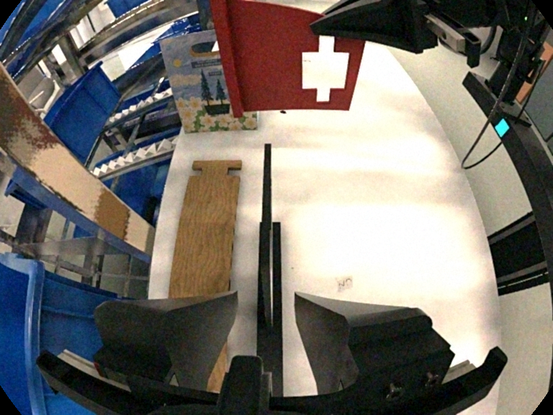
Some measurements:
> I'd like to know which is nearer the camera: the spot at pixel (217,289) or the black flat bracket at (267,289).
the black flat bracket at (267,289)
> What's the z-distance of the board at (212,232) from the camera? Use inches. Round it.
about 10 in
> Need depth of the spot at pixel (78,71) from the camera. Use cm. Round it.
about 59 cm
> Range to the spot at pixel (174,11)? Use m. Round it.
about 0.54 m
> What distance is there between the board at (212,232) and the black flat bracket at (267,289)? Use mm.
about 142 mm
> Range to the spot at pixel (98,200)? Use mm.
about 161 mm
